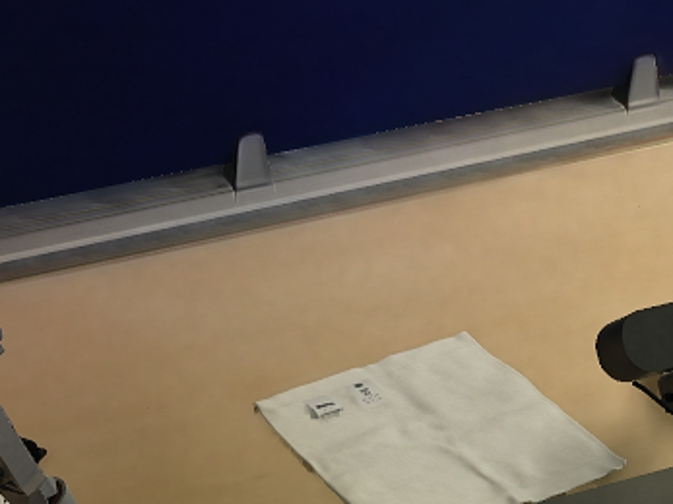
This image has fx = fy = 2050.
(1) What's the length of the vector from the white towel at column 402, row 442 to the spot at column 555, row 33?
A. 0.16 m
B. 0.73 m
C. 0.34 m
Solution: B
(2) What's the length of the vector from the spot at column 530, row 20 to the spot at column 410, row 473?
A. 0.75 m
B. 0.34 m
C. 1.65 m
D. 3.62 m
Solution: A
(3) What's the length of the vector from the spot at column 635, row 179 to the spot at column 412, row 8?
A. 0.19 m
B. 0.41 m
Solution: B
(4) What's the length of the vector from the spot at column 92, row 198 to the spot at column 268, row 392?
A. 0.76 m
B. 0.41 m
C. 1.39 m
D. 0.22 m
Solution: B
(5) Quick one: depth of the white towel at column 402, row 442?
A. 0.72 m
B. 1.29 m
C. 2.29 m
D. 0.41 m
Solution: C
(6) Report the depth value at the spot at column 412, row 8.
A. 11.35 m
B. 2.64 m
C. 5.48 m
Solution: B
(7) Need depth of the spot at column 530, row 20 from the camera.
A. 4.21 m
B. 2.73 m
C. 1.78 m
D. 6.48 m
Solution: B
